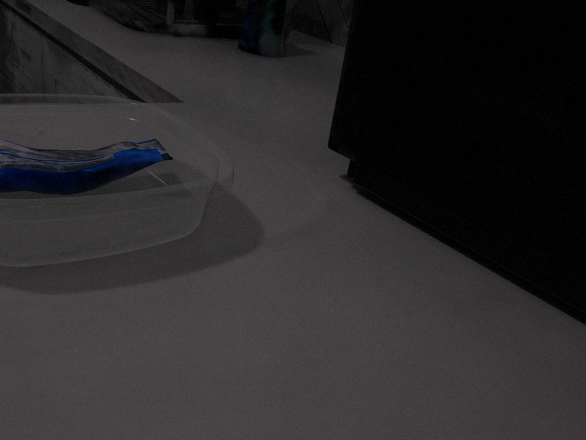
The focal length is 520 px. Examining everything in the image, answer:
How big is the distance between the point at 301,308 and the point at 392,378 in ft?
0.198

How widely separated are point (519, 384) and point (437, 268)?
0.340 ft

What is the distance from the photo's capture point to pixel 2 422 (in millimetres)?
183

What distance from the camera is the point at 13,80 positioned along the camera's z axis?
1.179m

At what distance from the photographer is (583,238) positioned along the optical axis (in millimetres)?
300

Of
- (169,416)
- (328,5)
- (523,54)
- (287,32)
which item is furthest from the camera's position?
(328,5)

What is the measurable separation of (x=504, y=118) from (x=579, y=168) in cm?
5.3

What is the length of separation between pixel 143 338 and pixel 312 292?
98mm

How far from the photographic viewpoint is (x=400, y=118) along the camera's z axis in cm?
37.9

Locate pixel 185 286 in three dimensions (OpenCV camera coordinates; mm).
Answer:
(-57, 35, 274)

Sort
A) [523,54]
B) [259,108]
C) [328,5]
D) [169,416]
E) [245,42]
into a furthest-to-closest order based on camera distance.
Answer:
[328,5], [245,42], [259,108], [523,54], [169,416]

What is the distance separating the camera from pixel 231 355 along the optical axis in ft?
0.768

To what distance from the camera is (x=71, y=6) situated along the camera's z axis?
1017 millimetres

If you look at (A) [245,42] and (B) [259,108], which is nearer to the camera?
(B) [259,108]

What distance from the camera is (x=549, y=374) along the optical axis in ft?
0.871

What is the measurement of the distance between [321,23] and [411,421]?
120.8cm

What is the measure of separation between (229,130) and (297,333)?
1.004ft

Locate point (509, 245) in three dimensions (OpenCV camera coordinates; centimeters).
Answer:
(13.9, 1.7, 33.4)

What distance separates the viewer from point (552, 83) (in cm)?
29.7

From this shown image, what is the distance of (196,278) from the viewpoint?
28.2cm

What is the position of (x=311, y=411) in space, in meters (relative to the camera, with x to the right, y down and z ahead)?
(0.007, 0.079, 0.214)

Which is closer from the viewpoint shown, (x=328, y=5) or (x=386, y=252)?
(x=386, y=252)

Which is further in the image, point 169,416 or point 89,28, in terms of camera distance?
point 89,28
